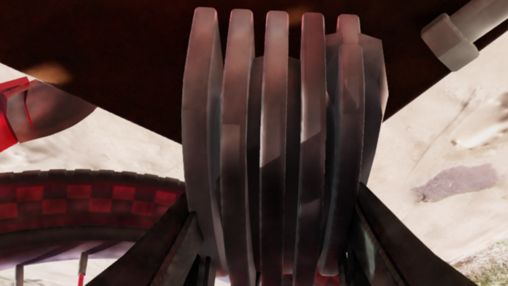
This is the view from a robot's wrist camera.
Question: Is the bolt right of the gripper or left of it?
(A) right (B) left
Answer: A

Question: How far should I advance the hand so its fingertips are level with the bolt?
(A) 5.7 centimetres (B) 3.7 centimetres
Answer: B

